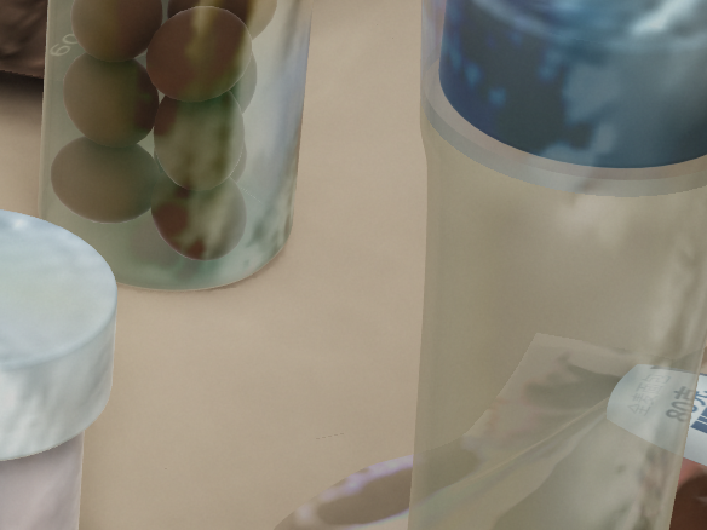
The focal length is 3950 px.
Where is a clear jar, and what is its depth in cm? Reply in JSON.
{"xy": [176, 99], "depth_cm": 75.8}
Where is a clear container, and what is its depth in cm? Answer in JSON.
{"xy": [578, 301], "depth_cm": 59.1}
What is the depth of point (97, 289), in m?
0.67
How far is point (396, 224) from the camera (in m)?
0.81
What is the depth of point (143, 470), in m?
0.73
